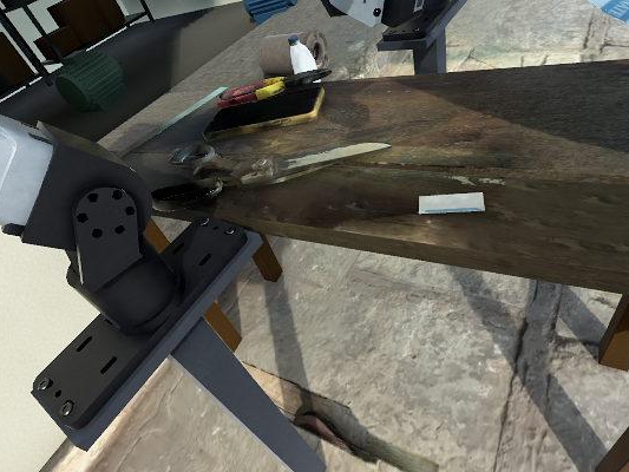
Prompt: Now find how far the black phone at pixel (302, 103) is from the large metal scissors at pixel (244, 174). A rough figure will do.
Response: 16 centimeters.

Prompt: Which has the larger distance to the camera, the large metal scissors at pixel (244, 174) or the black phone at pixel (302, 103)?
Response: The black phone.

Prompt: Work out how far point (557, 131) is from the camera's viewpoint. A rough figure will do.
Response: 35 centimeters.

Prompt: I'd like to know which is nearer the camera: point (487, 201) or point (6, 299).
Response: Point (487, 201).

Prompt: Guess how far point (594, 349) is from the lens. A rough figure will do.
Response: 70 centimeters.

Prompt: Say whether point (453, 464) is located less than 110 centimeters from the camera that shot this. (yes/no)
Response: Yes.

